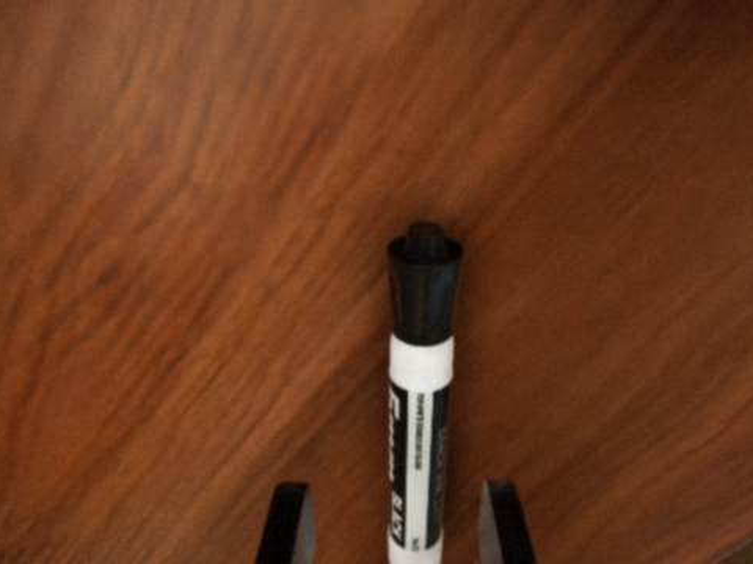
How far is pixel x=563, y=104 beyond where the jaws currently end, along the gripper axis?
Answer:
The remaining forward travel before the fingers are even with pixel x=563, y=104 is 4.1 cm.
fingertips—pixel x=458, y=176 distance?
Answer:
The separation between the fingertips and pixel x=458, y=176 measures 7.8 cm.
How far away from the fingertips is pixel x=515, y=245?
Answer:
From the end effector fingertips to pixel x=515, y=245 it is 6.9 cm.
Does pixel x=563, y=104 appear on the left or right relative to the tool tip?
Answer:
Pixel x=563, y=104 is positioned to the gripper's right.
In this wrist-cam shot, should you move up or down to point straight at pixel x=563, y=104?
Answer:
The gripper, to aim squarely at pixel x=563, y=104, must move in the image up.
